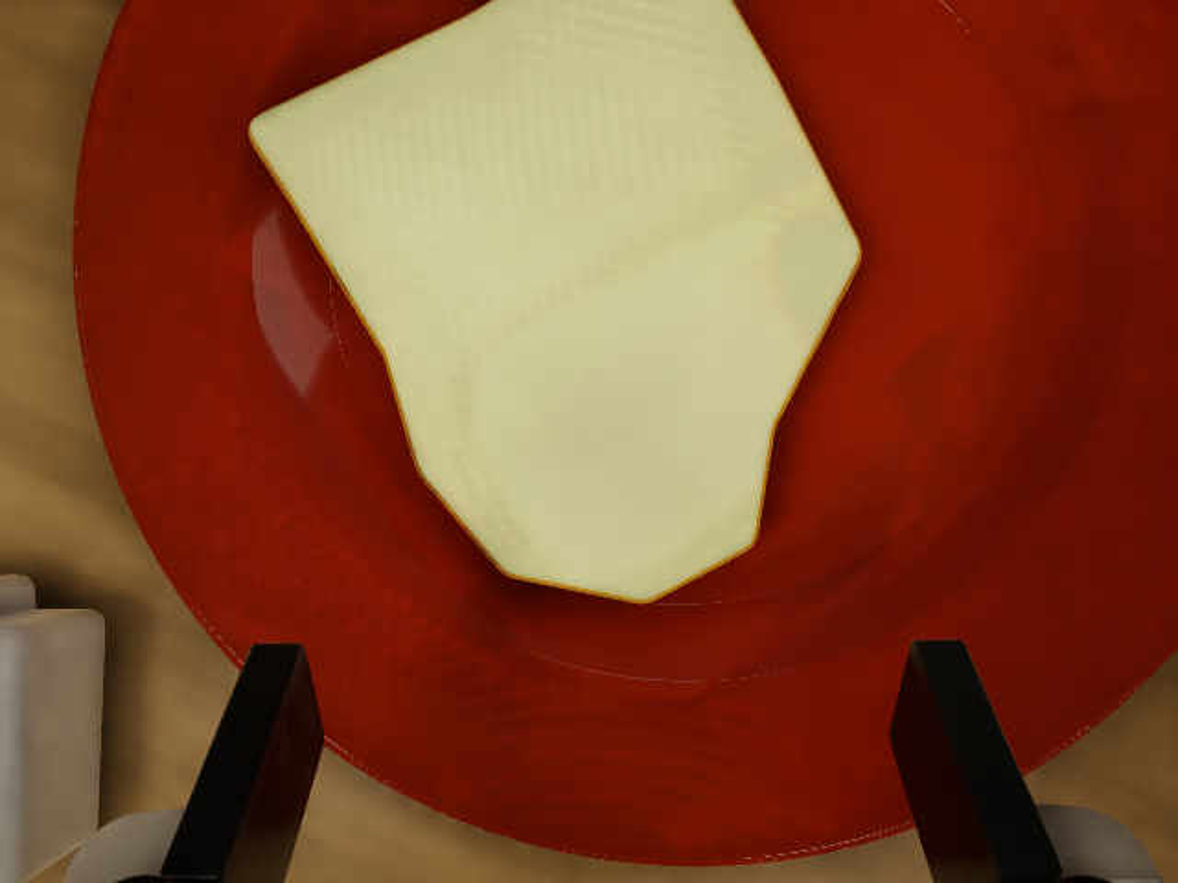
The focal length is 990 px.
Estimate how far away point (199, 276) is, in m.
0.211
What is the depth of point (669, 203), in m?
0.192
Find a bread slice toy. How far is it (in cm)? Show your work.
Location: (588, 206)
Edges: (466, 14), (739, 555)
Size in the image = √((739 - 466)² + (555 - 14)²) = 606 px
Physical size ≈ 11.8 cm
Depth = focal length × physical size / size in the image = 990 × 11.8 / 606 = 19.3 cm
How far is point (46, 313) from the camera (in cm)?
22.9
